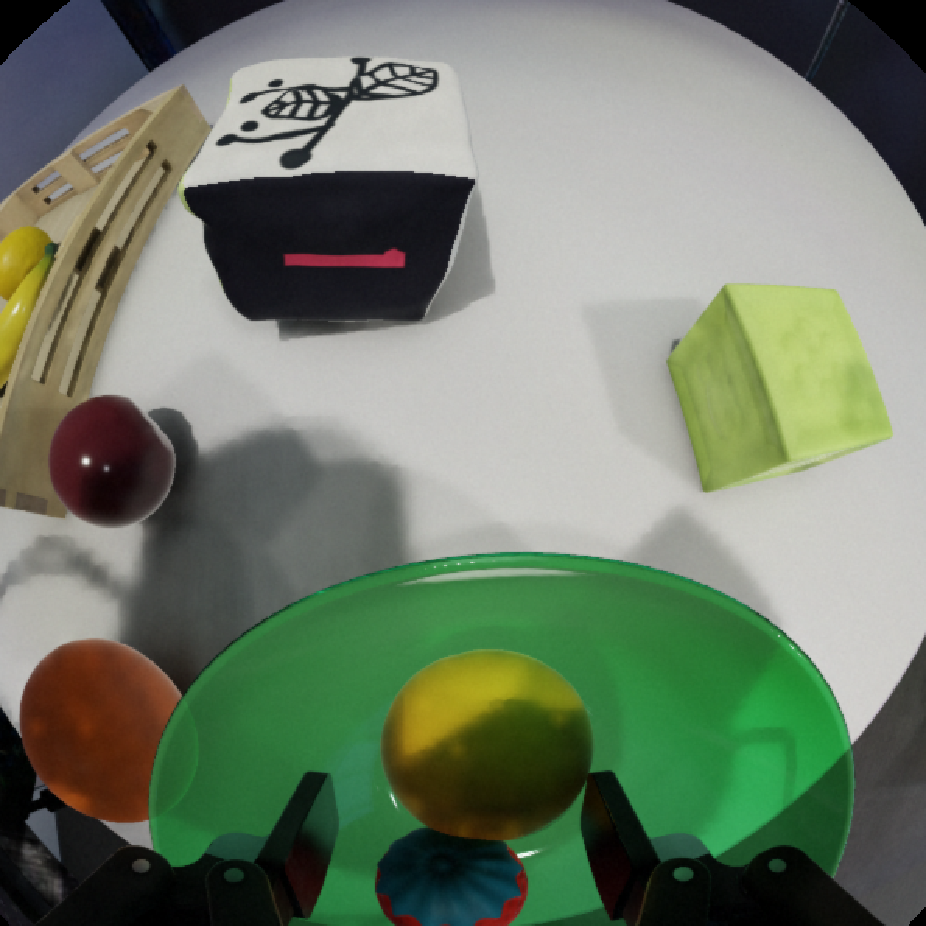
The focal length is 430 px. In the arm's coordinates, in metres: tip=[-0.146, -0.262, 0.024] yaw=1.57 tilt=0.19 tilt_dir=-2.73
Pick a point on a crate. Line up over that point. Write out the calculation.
Crate: at (58, 366)
Going straight down, the gripper lands at: (465, 754)
Offset right in the picture ≈ -0.205 m
Offset up in the picture ≈ 0.153 m
Picture right, in the arm's axes = (cos(yaw), sin(yaw)) = (cos(1.57), sin(1.57)) = (0.001, 1.000)
Picture up, in the arm's axes = (-sin(yaw), cos(yaw)) = (-1.000, 0.001)
Move = offset right × picture right + offset up × picture up = -0.205 × (0.001, 1.000) + 0.153 × (-1.000, 0.001) = (-0.153, -0.205) m
Target = tip + move = (-0.146, -0.262) + (-0.153, -0.205) = (-0.299, -0.467) m
Length of the move = √((-0.153)² + (-0.205)²) = 0.256 m
Lined up before the move (within 0.02 m)? 0.256 ≥ 0.02, so no
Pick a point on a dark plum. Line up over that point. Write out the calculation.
Dark plum: at (120, 447)
Going straight down, the gripper lands at: (465, 754)
Offset right in the picture ≈ -0.117 m
Offset up in the picture ≈ 0.100 m
Picture right, in the arm's axes = (cos(yaw), sin(yaw)) = (cos(1.57), sin(1.57)) = (0.001, 1.000)
Picture up, in the arm's axes = (-sin(yaw), cos(yaw)) = (-1.000, 0.001)
Move = offset right × picture right + offset up × picture up = -0.117 × (0.001, 1.000) + 0.100 × (-1.000, 0.001) = (-0.100, -0.117) m
Target = tip + move = (-0.146, -0.262) + (-0.100, -0.117) = (-0.246, -0.379) m
Length of the move = √((-0.100)² + (-0.117)²) = 0.154 m
Lined up before the move (within 0.02 m)? 0.154 ≥ 0.02, so no
